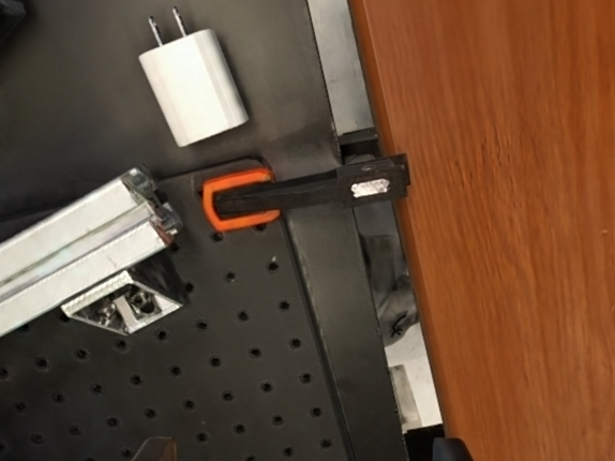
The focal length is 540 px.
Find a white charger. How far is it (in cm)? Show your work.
Location: (201, 106)
Edges: (152, 87), (224, 58)
Apparent size = sqrt((224 - 152)**2 + (87 - 58)**2) = 78 px
True size ~ 3.9 cm
Distance from the camera = focal length * true size / apparent size = 540 * 3.9 / 78 = 27.0 cm
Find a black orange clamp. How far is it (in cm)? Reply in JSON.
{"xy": [375, 174], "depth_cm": 25.9}
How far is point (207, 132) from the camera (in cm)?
27.1
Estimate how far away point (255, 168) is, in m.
0.29
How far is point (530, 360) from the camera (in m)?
0.33
